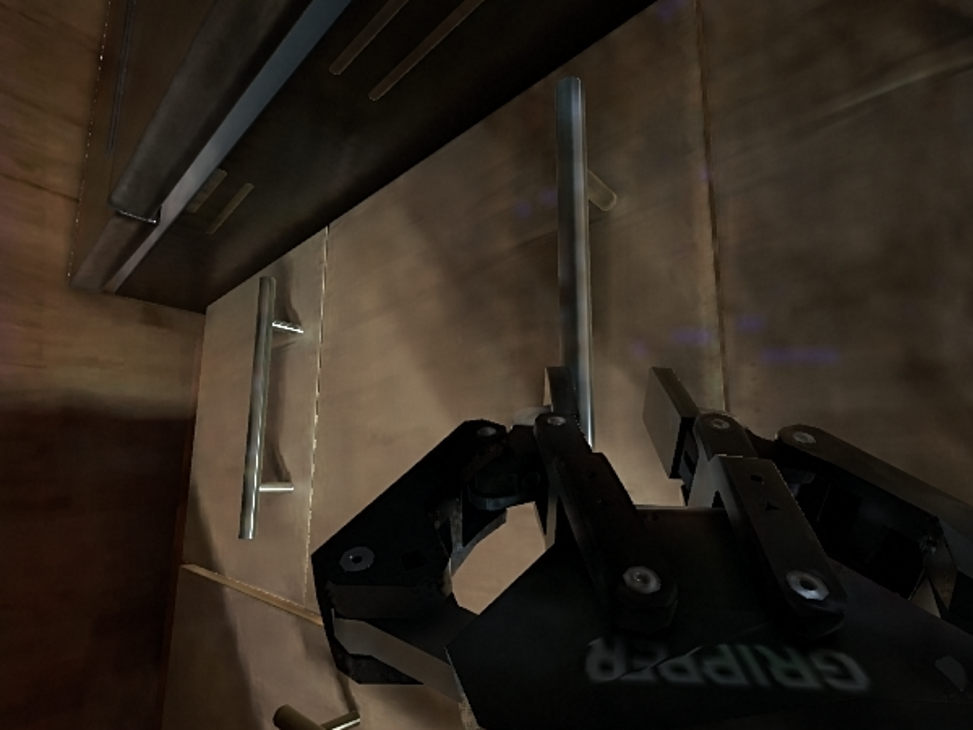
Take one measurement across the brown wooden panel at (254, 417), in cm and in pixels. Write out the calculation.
True size ≈ 27.7 cm
Endpoints: (243, 583), (264, 267)
Size in pixels = √((264 − 243)² + (583 − 267)²) = 317 px
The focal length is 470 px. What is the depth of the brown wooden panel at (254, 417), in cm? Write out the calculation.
Distance from the camera = focal length × true size ÷ size in pixels = 470 × 27.7 ÷ 317 = 41.1 cm
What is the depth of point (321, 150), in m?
0.324
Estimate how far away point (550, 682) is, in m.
0.067
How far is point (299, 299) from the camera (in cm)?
41.4
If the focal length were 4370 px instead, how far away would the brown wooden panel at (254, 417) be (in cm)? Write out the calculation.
Distance from the camera = focal length × true size ÷ size in pixels = 4370 × 27.7 ÷ 317 = 381.9 cm
